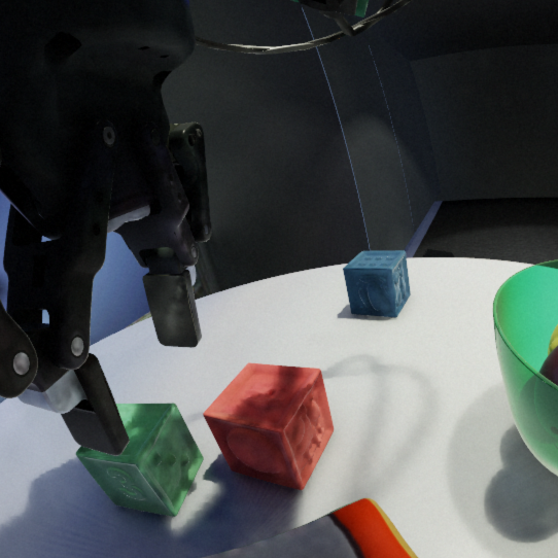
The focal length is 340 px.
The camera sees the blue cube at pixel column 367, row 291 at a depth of 34.4 cm.
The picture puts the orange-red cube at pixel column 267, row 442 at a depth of 16.6 cm.
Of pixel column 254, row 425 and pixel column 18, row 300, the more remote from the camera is pixel column 254, row 425.
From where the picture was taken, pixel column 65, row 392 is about 7.3 cm away.
